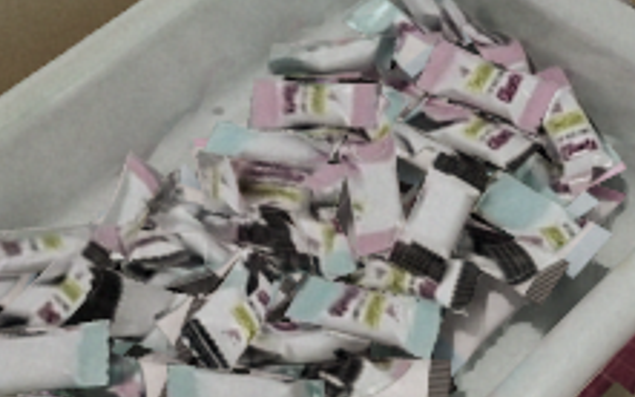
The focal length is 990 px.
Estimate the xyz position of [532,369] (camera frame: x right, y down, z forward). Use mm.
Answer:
(80, 64, 366)

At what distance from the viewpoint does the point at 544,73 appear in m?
0.481

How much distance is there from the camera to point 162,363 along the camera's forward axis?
1.433ft

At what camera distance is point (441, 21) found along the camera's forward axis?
521 millimetres

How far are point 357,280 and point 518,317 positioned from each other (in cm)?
7.8

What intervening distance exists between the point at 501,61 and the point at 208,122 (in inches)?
6.53

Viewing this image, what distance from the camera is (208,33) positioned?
1.724ft

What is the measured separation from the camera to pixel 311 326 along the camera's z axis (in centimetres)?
42.7

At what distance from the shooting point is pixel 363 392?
412 millimetres

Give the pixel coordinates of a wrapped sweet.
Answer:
(283,113)

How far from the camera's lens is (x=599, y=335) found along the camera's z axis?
1.213 ft

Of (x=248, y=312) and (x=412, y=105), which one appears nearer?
(x=248, y=312)

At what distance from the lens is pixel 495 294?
447mm

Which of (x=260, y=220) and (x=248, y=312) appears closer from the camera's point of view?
(x=248, y=312)

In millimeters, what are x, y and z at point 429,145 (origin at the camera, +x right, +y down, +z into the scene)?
(54, -26, 471)

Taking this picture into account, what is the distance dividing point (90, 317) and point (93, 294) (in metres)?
0.010

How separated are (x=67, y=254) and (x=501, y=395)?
0.207m
